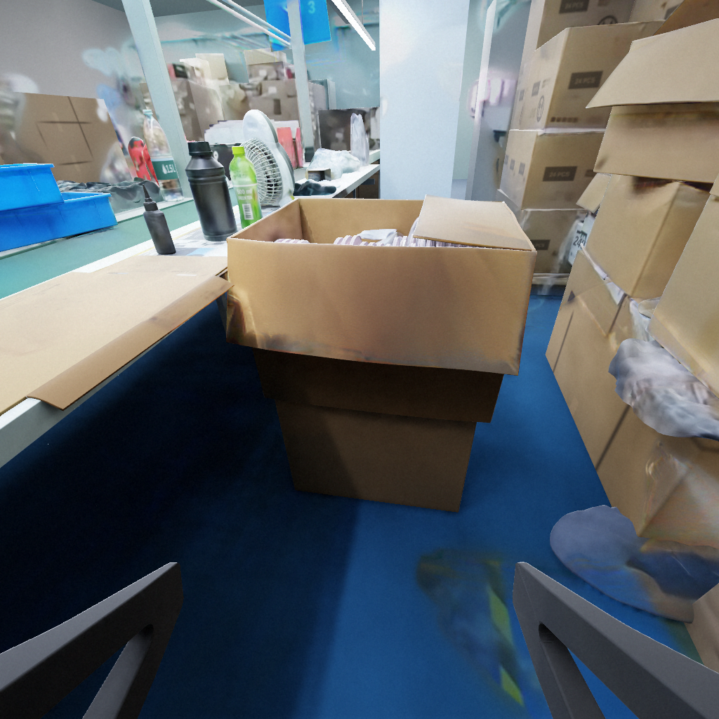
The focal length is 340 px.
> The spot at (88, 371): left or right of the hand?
The spot at (88, 371)? left.
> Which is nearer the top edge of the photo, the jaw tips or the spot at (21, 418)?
The spot at (21, 418) is closer to the top edge than the jaw tips.
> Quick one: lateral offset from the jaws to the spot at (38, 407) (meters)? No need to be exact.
0.34 m left, more or less.
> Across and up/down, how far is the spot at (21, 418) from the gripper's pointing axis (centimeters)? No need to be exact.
It's 34 cm left and 4 cm down.
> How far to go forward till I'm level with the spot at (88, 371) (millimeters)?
Roughly 312 mm ahead of the tips.
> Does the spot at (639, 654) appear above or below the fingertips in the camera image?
The spot at (639, 654) appears below the fingertips in the camera image.
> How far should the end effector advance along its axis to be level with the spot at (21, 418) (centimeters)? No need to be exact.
Roughly 24 cm ahead of the tips.
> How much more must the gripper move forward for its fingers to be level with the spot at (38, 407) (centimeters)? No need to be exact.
26 cm ahead.
